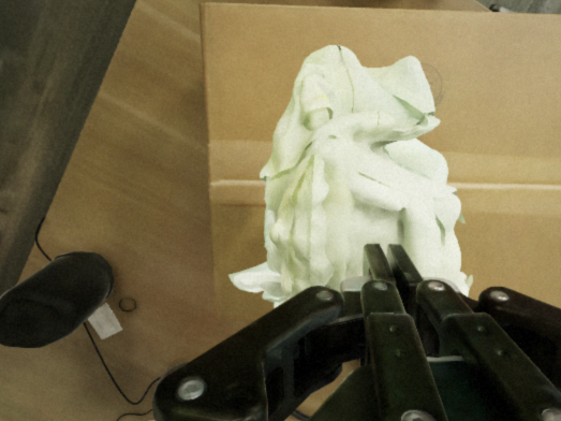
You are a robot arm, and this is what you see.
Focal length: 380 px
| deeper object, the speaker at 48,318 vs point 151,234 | Point 151,234. |
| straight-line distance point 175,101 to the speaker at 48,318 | 38.0 cm. |
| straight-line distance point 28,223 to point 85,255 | 99.1 cm. |
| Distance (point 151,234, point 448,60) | 58.3 cm. |
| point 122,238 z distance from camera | 74.9 cm. |
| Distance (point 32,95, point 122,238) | 96.4 cm. |
